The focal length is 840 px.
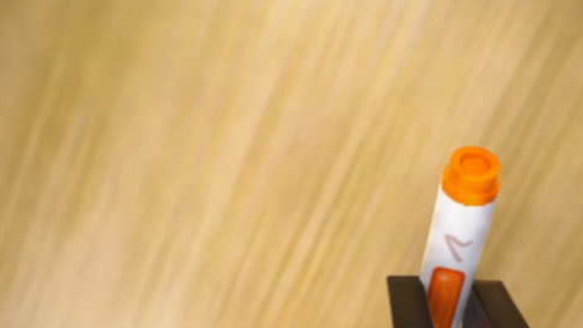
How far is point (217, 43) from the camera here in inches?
9.72

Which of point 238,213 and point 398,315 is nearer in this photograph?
point 398,315

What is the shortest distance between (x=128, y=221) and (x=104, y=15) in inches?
2.54

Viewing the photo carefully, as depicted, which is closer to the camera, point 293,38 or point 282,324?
point 293,38

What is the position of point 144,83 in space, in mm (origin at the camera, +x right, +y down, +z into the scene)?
(-44, -24, 253)

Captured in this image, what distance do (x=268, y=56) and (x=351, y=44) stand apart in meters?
0.025

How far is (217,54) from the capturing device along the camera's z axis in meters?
0.248

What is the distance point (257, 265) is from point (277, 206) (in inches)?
0.83

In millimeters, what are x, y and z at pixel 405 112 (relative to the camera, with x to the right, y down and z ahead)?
(34, -15, 249)

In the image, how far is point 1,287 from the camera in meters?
0.279

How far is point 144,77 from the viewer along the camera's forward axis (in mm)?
252

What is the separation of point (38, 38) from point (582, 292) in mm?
184

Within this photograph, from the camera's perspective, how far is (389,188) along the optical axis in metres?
0.257

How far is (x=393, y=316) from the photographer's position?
14.8 centimetres

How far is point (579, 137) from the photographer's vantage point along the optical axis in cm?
24.7

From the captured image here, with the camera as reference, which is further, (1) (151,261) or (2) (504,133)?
(1) (151,261)

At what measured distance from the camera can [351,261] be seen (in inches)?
10.46

